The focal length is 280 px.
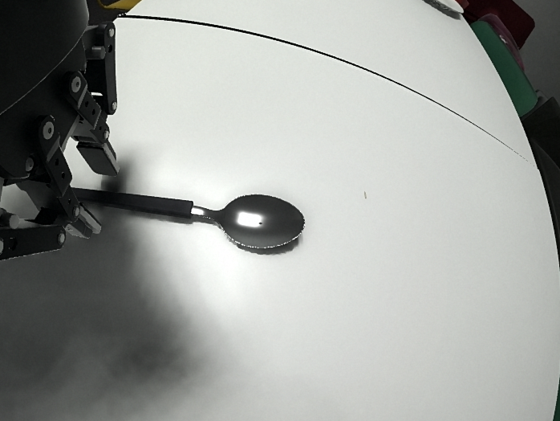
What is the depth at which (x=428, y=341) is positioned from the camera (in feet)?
0.648

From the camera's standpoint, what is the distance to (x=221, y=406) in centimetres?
15.0

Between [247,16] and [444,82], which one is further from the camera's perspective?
[444,82]

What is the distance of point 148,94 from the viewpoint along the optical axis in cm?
22.7

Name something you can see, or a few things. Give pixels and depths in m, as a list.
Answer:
- round plate (448,4): 0.603 m
- spoon (278,222): 0.200 m

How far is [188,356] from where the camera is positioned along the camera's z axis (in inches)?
6.26

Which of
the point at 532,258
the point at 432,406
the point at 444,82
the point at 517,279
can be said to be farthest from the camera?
the point at 444,82

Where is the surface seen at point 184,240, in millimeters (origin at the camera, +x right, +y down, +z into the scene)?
(-68, 21, 188)

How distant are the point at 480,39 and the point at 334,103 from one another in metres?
0.896

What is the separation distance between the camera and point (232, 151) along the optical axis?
223 millimetres

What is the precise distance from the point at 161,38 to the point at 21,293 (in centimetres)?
29.4

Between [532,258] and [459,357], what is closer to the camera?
[459,357]

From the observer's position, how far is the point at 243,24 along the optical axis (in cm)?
29.6

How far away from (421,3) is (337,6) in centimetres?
38.1

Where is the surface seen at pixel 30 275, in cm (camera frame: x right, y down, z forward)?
(-19.0, 4.8, 14.7)

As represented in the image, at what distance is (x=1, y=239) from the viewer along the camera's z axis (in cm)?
6.5

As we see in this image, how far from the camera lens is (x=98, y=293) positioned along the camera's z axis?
159mm

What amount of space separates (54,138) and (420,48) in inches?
20.51
